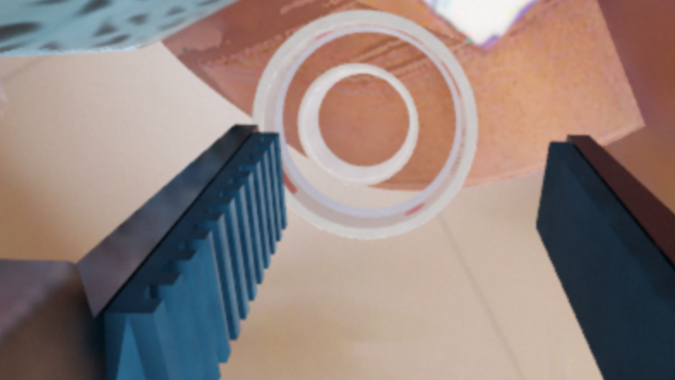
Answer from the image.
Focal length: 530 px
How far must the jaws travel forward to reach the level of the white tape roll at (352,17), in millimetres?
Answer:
The approach depth from the fingertips to the white tape roll at (352,17) is about 117 millimetres.
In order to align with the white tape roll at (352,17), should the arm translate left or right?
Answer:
The white tape roll at (352,17) lies to the gripper's left.
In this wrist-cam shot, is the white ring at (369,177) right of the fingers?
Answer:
nope
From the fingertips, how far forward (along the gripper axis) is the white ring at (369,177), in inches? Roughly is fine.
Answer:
Along the tool axis, the white ring at (369,177) sits beyond the tool tip by 4 inches.
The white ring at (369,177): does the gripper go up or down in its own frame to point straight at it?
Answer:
In the tool frame, the vertical direction toward the white ring at (369,177) is down.
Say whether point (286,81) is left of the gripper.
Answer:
yep
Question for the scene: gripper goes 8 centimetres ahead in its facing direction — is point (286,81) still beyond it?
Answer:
yep
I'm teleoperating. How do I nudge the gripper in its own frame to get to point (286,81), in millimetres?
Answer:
The fingertips will meet point (286,81) after a gripper-frame move of 51 millimetres left, 15 millimetres down and 141 millimetres forward.
